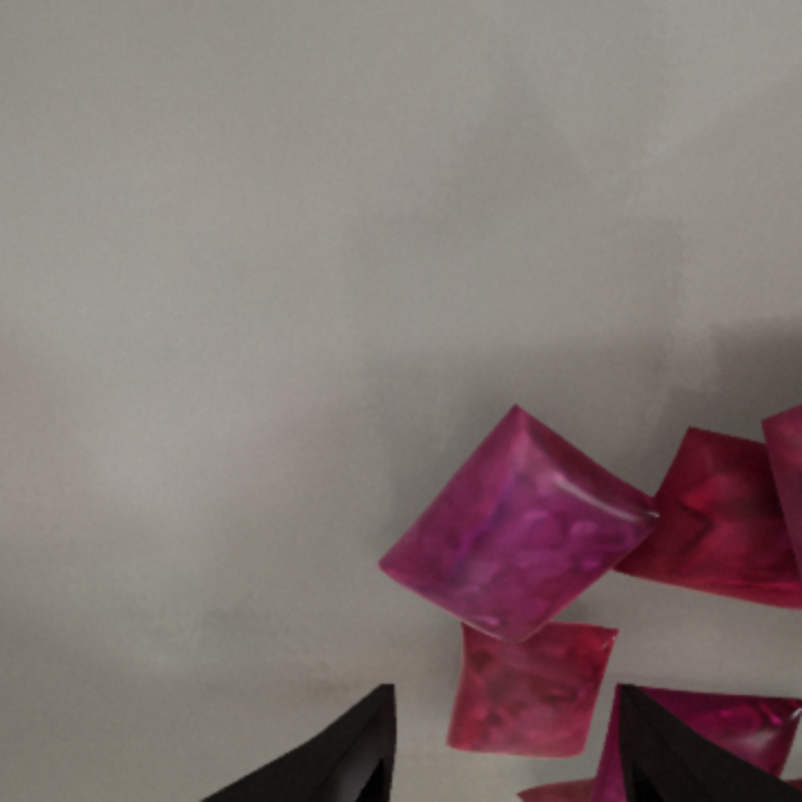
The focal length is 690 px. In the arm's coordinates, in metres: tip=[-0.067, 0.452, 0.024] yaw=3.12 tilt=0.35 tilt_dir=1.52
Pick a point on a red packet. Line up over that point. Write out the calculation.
Red packet: pixel (549, 720)
Going straight down, the gripper lands at: (507, 687)
Error right in the picture ≈ 0.009 m
Error up in the picture ≈ -0.011 m
Picture right, in the arm's axes = (cos(yaw), sin(yaw)) = (cos(3.12), sin(3.12)) = (-1.000, 0.022)
Picture up, in the arm's axes = (-sin(yaw), cos(yaw)) = (-0.022, -1.000)
Move = error right × picture right + error up × picture up = 0.009 × (-1.000, 0.022) + (-0.011) × (-0.022, -1.000) = (-0.009, 0.011) m
New position = tip + move = (-0.067, 0.452) + (-0.009, 0.011) = (-0.076, 0.463) m
Length of the move = √((-0.009)² + 0.011²) = 0.014 m
Lined up before the move (within 0.02 m)? 0.014 < 0.02, so yes
